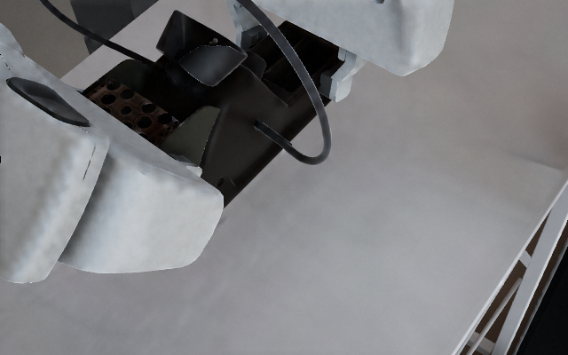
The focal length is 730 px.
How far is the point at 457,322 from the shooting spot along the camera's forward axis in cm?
47.7

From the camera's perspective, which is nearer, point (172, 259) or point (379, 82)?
point (172, 259)

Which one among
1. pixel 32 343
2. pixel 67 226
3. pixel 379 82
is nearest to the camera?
pixel 67 226

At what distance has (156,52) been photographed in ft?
2.125

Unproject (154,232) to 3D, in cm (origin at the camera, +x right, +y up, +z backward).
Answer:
(-5.3, -2.3, -30.1)

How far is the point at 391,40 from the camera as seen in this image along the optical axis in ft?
1.397

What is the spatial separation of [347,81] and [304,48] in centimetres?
4.8

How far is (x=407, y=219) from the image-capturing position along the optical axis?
0.527 metres

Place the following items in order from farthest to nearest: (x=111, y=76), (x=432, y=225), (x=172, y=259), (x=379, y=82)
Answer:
1. (x=379, y=82)
2. (x=432, y=225)
3. (x=111, y=76)
4. (x=172, y=259)

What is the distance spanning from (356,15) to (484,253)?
0.191 meters

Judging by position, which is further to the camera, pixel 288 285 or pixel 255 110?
pixel 288 285

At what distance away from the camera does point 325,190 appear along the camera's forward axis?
54.7cm

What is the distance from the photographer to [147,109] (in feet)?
1.459

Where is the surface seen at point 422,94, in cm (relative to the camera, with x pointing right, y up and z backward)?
(11.4, 6.8, -59.9)

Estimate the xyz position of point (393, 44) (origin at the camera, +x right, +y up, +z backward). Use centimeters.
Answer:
(6.4, 7.8, -42.6)

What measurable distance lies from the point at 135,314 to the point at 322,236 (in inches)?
5.55

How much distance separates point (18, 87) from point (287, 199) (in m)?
0.301

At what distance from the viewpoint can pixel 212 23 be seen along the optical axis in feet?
2.187

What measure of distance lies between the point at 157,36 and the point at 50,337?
0.294 meters

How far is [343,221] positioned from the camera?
20.83 inches

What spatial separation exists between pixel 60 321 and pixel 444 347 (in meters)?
0.256

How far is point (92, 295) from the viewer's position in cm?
50.4

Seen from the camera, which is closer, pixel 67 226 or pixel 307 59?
pixel 67 226
